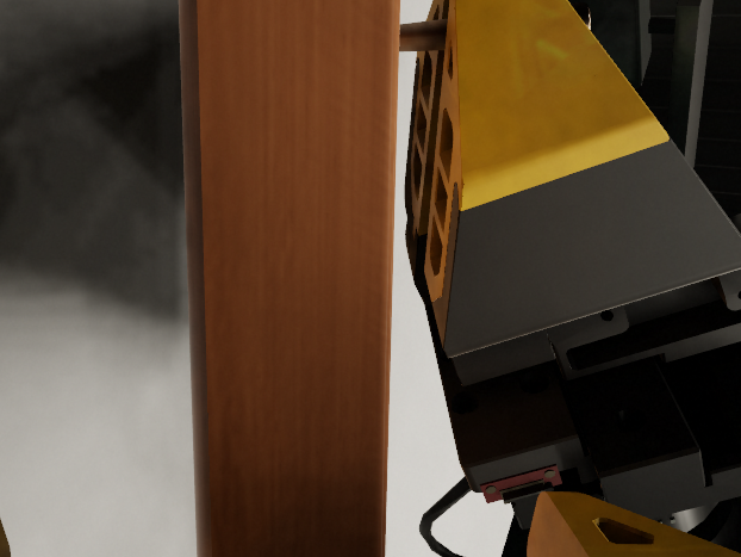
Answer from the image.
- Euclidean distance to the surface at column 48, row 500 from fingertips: 12.5 cm.
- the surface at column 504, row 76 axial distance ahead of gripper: 6.5 cm.
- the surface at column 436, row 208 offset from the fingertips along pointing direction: 7.3 cm.
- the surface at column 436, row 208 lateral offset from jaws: 3.0 cm to the right.
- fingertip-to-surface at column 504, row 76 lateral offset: 3.8 cm to the right.
